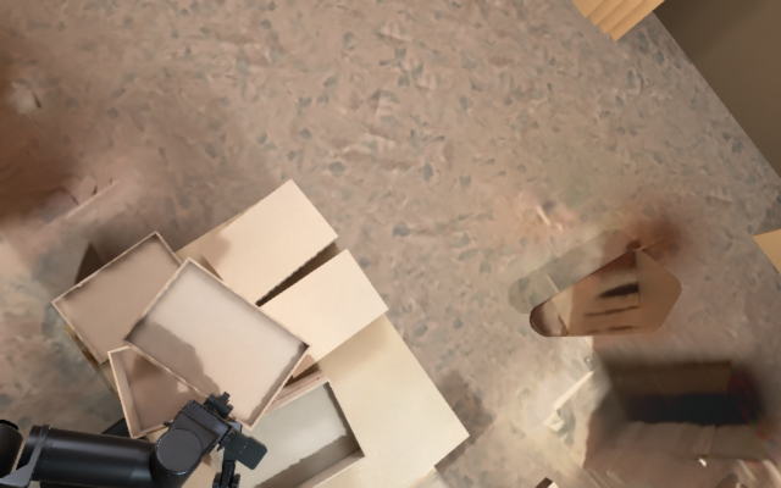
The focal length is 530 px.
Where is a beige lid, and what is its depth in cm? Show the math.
Position in the image: (192, 323)
Opposite edges: (153, 298), (280, 389)
Size in pixels = √((280 - 153)² + (389 - 298)²) = 156 px
Actual size ≈ 35.8 cm
Depth = focal length × actual size / size in pixels = 530 × 35.8 / 156 = 121.6 cm
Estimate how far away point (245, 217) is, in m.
1.623
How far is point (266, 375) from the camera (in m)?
1.240
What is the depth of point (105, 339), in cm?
158.8
